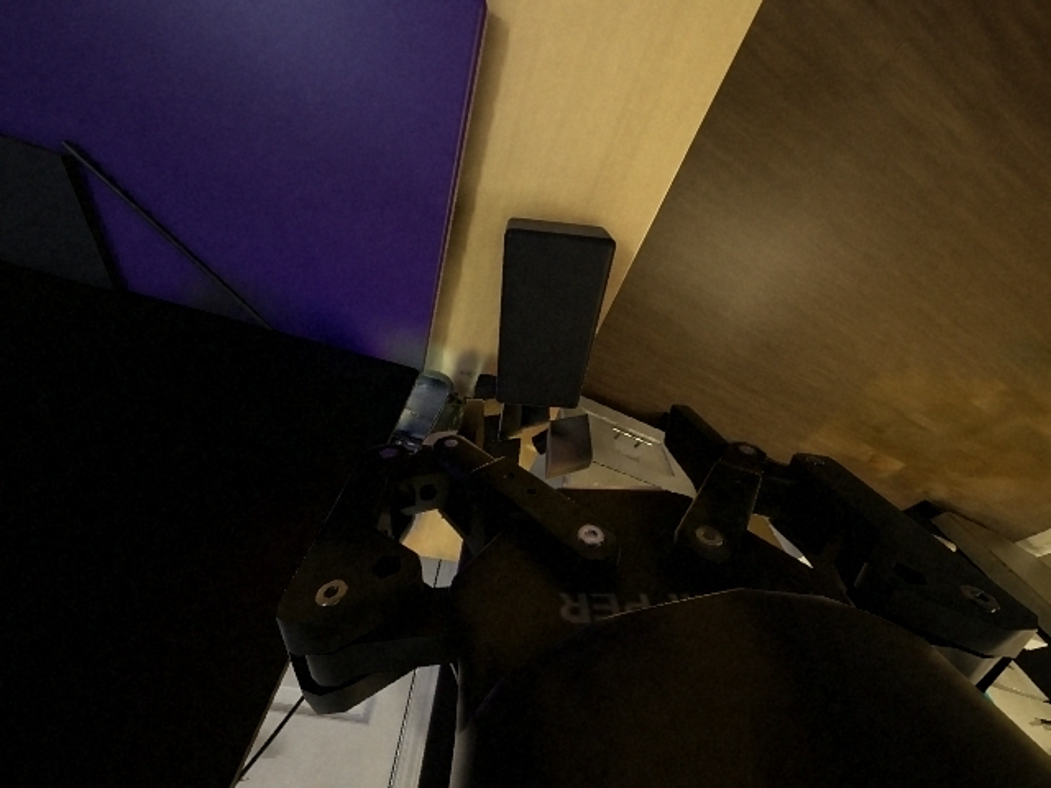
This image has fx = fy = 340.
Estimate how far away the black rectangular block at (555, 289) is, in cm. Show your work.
Real span: about 14.6 cm
Edge pixels: (545, 407), (561, 221)
Apparent span = sqrt((561 - 545)^2 + (407 - 221)^2) = 187 px
Distance = focal length * real span / apparent span = 340 * 14.6 / 187 = 26.5 cm
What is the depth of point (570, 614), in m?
0.063
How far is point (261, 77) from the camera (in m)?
0.198
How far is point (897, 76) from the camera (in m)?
0.746
